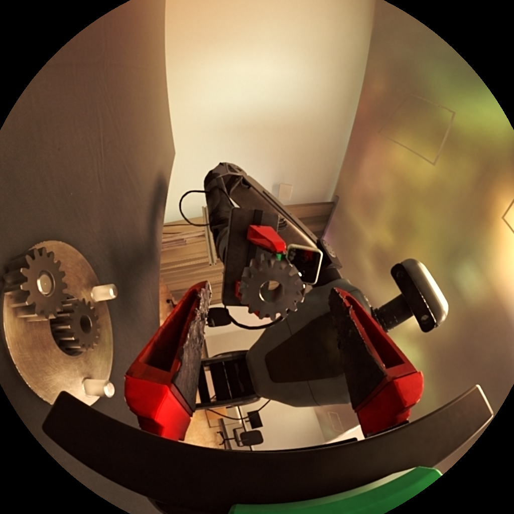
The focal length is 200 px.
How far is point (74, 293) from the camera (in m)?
0.116
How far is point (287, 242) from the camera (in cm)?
54.8
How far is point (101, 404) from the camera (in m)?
0.104
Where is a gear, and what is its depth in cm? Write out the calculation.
Position in the image: (273, 272)
Opposite edges: (241, 277), (303, 298)
Apparent size = sqrt((303 - 241)^2 + (298 - 277)^2) = 65 px
True size: about 4.2 cm
Depth = focal length * true size / apparent size = 200 * 4.2 / 65 = 12.9 cm
